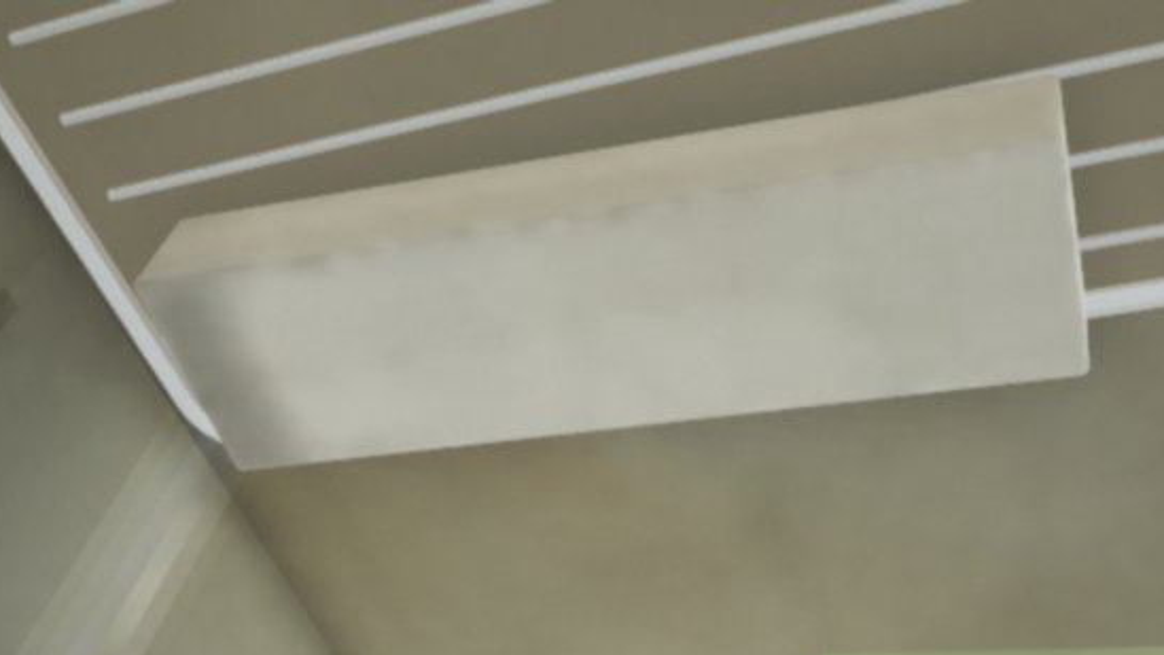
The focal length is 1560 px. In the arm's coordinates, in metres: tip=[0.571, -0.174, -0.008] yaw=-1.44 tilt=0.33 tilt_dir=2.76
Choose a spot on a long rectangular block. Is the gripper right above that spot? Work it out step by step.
Long rectangular block: pixel (721, 293)
Going straight down, the gripper lands at: (728, 93)
Error right in the image ≈ 0.001 m
Error up in the image ≈ -0.013 m
Image right, in the arm's axes = (cos(yaw), sin(yaw)) = (cos(-1.44), sin(-1.44)) = (0.130, -0.991)
Image up, in the arm's axes = (-sin(yaw), cos(yaw)) = (0.991, 0.130)
Move = error right × image right + error up × image up = 0.001 × (0.130, -0.991) + (-0.013) × (0.991, 0.130) = (-0.013, -0.003) m
Goal = tip + move = (0.571, -0.174) + (-0.013, -0.003) = (0.558, -0.177) m
Distance to move = √((-0.013)² + (-0.003)²) = 0.013 m
Lined up (within 0.02 m)? 0.013 < 0.02, so yes
